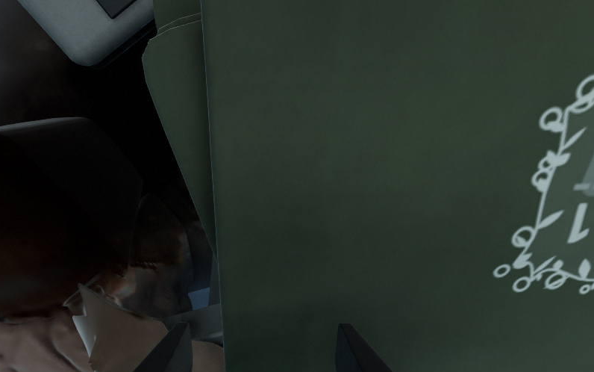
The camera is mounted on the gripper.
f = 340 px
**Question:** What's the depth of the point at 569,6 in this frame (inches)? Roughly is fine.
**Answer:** 3 in.

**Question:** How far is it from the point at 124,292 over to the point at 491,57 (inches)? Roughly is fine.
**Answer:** 24 in.

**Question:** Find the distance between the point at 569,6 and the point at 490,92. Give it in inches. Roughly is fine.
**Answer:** 1 in.

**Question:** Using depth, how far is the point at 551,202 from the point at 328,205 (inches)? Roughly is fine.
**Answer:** 3 in.

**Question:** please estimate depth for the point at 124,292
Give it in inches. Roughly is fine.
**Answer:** 22 in.

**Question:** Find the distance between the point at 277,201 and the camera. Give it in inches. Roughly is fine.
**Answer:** 4 in.

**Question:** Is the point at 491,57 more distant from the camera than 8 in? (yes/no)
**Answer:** No.

